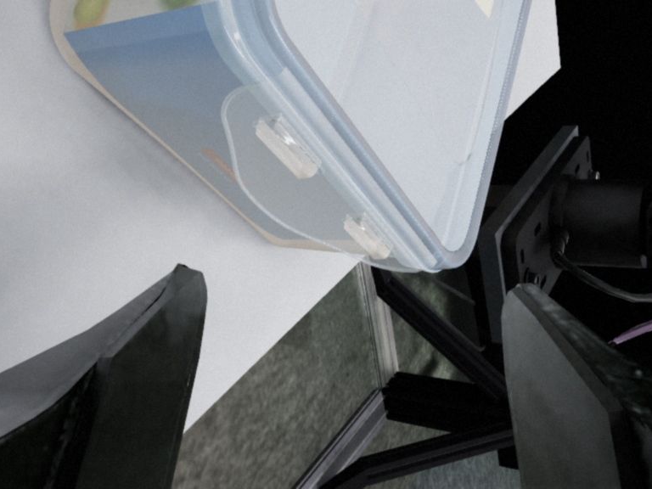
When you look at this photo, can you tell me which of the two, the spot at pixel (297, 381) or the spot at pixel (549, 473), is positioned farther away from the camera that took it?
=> The spot at pixel (297, 381) is deeper.
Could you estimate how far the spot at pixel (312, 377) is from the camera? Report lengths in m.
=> I'd say 1.36 m.
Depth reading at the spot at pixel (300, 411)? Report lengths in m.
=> The spot at pixel (300, 411) sits about 1.33 m away.
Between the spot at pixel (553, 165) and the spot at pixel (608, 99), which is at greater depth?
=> The more distant is the spot at pixel (608, 99).
